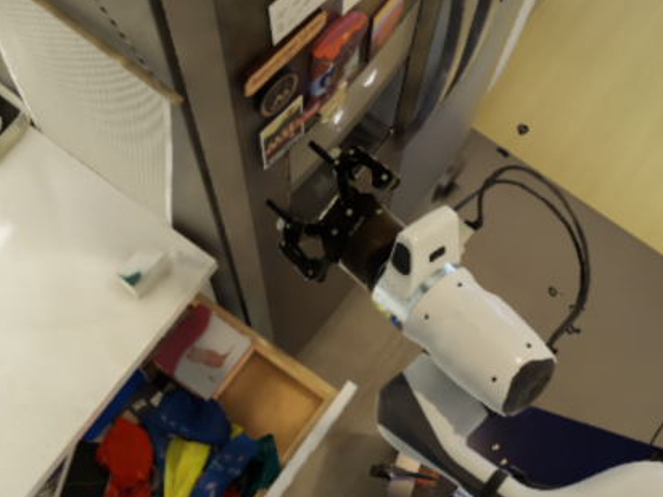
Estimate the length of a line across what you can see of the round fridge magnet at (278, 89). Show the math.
Physical size ≈ 6.0 cm
Edge pixels: (255, 113), (297, 71)
Size in pixels = √((297 − 255)² + (113 − 71)²) = 59 px
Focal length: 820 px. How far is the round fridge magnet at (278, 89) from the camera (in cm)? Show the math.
Depth = focal length × physical size ÷ size in pixels = 820 × 6.0 ÷ 59 = 83.4 cm
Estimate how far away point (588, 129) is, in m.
2.479
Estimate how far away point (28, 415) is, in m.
1.333
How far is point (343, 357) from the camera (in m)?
2.318
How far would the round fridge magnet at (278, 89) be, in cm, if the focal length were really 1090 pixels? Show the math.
Depth = focal length × physical size ÷ size in pixels = 1090 × 6.0 ÷ 59 = 110.8 cm
